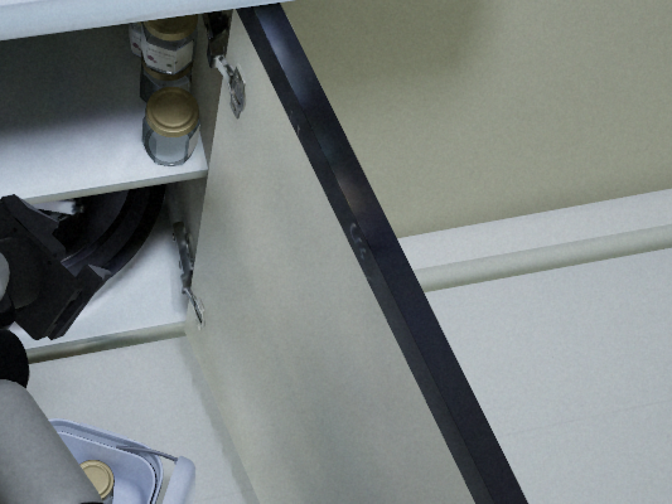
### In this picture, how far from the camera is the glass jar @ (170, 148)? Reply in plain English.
From the viewpoint of this photo, the glass jar @ (170, 148) is 54.7 inches away.

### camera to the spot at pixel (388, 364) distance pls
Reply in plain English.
In this image, the depth of the spot at pixel (388, 364) is roughly 42.2 inches.

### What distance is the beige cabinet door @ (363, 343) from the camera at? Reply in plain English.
The beige cabinet door @ (363, 343) has a depth from the camera of 43.8 inches.

